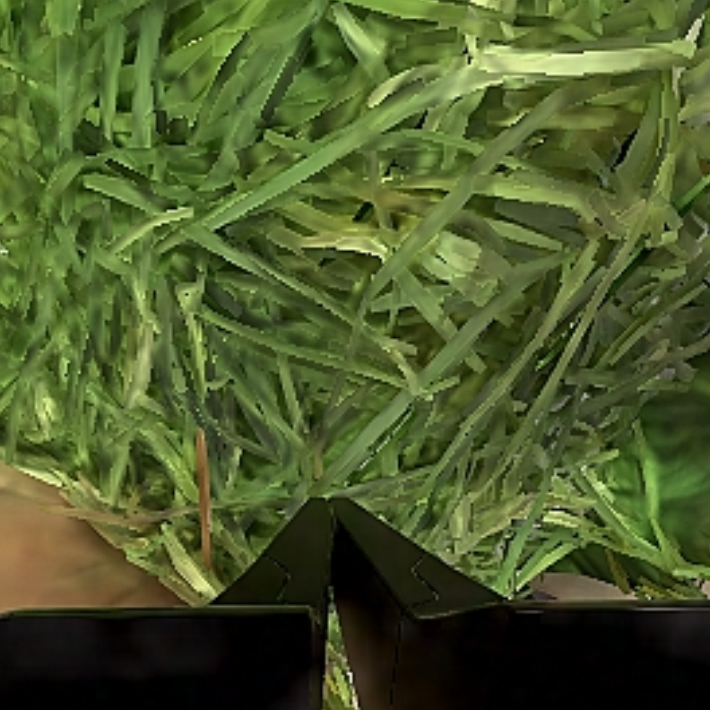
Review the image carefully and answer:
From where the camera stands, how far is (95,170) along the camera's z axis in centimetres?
22.0

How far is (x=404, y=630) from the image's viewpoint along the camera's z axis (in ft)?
0.178

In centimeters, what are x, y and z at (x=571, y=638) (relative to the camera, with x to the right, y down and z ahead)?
(1.6, 2.3, 3.6)

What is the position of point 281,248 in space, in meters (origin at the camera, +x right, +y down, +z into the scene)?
(-0.034, -0.030, 0.212)

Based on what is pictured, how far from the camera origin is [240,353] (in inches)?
8.52

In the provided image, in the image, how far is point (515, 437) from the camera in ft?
0.745

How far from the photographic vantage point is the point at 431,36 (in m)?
0.196

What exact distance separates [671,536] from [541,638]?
1.066ft

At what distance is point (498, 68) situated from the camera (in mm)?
186

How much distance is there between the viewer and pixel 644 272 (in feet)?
0.786

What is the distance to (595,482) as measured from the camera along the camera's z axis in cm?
31.0

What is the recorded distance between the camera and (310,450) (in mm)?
220

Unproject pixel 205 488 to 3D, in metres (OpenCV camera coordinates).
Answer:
(-0.070, 0.067, 0.207)
